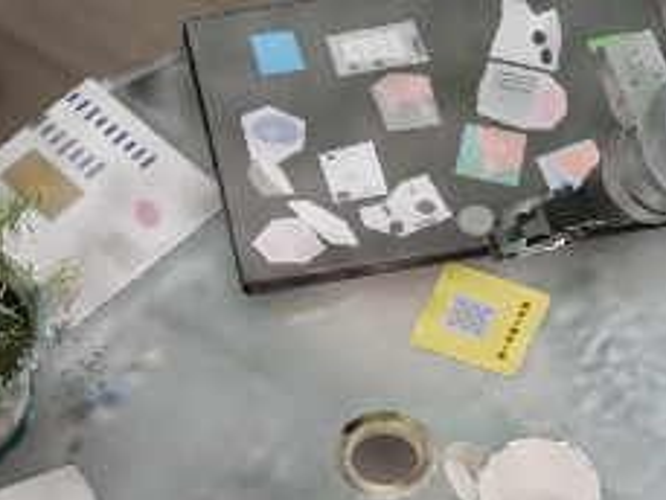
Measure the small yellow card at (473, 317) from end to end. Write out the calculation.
Physical size ≈ 8.1 cm
Edge pixels: (428, 302), (531, 337)
Size in pixels = √((531 − 428)² + (337 − 302)²) = 109 px
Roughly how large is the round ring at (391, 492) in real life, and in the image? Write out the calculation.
Physical size ≈ 7.6 cm
Edge pixels: (332, 456), (438, 456)
Size in pixels = 438 − 332 = 106 px
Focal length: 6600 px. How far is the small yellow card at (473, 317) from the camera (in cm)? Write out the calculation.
Depth = focal length × physical size ÷ size in pixels = 6600 × 8.1 ÷ 109 = 490.5 cm
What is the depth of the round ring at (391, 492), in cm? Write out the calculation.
Depth = focal length × physical size ÷ size in pixels = 6600 × 7.6 ÷ 106 = 473.2 cm
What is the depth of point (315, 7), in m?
4.912
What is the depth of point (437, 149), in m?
4.850
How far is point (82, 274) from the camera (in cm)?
480.5
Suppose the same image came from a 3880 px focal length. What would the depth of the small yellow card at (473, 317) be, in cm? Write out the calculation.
Depth = focal length × physical size ÷ size in pixels = 3880 × 8.1 ÷ 109 = 288.3 cm
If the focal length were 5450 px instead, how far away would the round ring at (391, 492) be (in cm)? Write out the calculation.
Depth = focal length × physical size ÷ size in pixels = 5450 × 7.6 ÷ 106 = 390.8 cm
